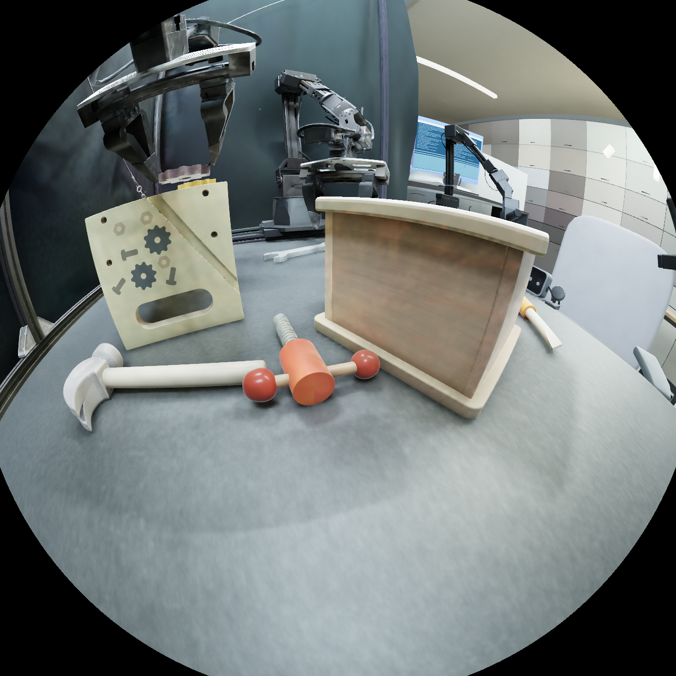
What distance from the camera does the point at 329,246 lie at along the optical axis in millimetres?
172

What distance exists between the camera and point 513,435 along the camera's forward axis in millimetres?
115

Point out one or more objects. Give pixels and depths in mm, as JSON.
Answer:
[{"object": "hammer", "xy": [90, 381], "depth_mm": 111}, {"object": "wooden box", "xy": [440, 326], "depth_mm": 130}, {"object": "wooden bench", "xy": [142, 253], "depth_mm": 149}, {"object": "purple disc", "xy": [188, 172], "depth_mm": 163}]

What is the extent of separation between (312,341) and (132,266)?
167 mm

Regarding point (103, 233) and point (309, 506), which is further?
point (103, 233)

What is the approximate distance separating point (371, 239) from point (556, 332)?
0.858 ft

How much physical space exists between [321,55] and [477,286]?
97.8cm

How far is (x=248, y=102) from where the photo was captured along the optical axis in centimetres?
49.4

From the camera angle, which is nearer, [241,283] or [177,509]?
[177,509]

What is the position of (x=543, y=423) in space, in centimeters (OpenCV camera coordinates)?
(13.6, 5.7, 11.9)

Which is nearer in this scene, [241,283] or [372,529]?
[372,529]

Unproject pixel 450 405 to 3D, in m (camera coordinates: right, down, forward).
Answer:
(0.067, 0.040, 0.134)

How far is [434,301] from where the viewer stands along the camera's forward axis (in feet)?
0.420

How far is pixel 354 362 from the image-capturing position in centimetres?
15.3

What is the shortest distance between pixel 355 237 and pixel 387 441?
12.3 centimetres

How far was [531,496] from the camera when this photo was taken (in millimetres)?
81

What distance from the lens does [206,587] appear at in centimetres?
5.1

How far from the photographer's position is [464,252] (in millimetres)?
104
